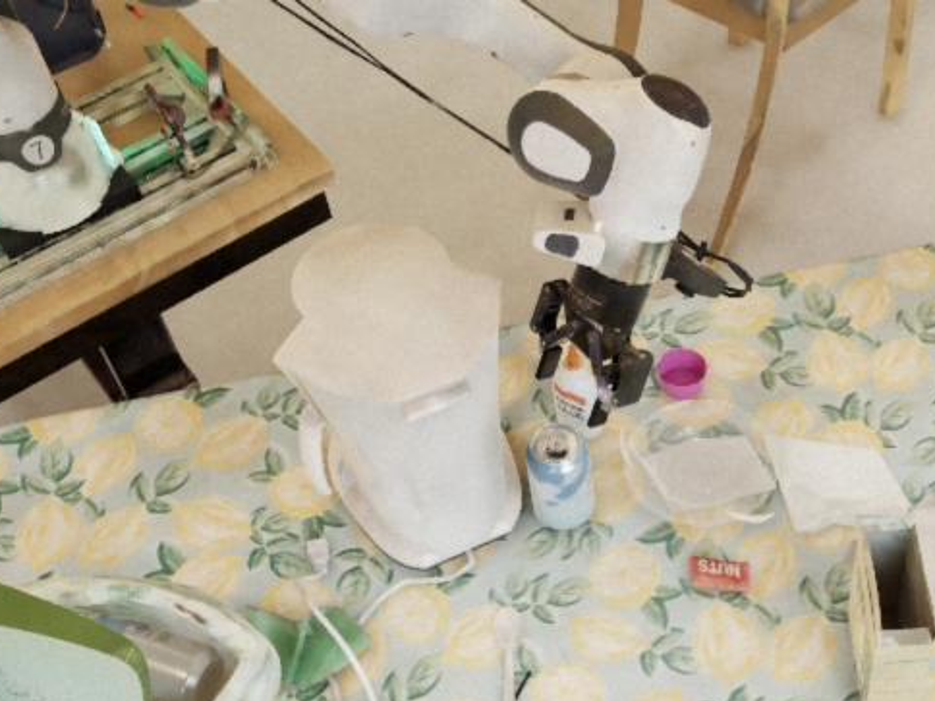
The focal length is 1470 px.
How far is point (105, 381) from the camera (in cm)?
247.6
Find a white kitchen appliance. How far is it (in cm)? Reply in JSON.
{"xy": [406, 408], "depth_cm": 132.4}
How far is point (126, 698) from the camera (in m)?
1.07
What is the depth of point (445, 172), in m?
3.03
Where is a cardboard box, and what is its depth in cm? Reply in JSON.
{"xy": [897, 626], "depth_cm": 150.4}
